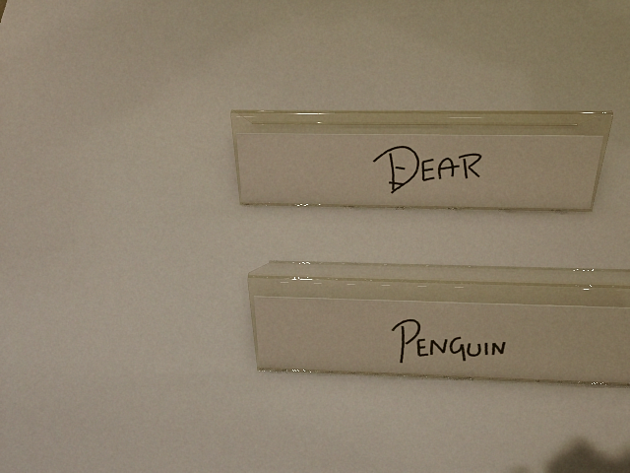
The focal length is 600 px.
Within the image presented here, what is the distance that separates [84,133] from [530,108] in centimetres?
28.2

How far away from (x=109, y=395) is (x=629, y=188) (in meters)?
0.303

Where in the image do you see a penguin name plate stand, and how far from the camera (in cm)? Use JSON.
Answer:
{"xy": [392, 316], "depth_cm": 28.1}

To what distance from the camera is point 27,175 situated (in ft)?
1.239

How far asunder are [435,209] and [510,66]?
11.9 centimetres

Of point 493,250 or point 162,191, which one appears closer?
point 493,250

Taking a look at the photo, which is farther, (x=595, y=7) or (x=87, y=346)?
(x=595, y=7)

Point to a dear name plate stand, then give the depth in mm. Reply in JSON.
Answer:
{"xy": [561, 168], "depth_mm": 323}

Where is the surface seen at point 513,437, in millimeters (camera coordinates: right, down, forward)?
(92, 93, 282)

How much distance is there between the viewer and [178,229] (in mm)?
350

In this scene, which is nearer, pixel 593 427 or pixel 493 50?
pixel 593 427

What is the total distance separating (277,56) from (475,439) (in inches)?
10.67

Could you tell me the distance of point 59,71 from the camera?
41.9 cm

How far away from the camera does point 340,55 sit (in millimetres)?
405

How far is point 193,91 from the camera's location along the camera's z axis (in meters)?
0.401

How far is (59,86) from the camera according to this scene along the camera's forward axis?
0.412 m

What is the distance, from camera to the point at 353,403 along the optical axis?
0.295 meters

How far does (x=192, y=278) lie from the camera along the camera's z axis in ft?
1.097

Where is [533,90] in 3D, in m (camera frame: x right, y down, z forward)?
(0.137, -0.092, 0.378)
